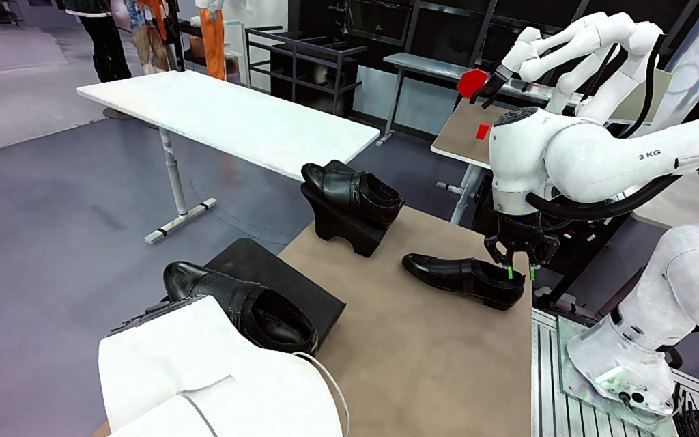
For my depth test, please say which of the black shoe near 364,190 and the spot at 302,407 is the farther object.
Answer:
the black shoe near 364,190
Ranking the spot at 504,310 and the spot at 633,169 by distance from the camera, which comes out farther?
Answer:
the spot at 504,310
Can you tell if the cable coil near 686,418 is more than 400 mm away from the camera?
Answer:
yes
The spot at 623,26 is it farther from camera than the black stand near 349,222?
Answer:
yes
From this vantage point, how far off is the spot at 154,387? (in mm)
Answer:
~188 mm
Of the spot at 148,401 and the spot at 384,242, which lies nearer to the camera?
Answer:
the spot at 148,401
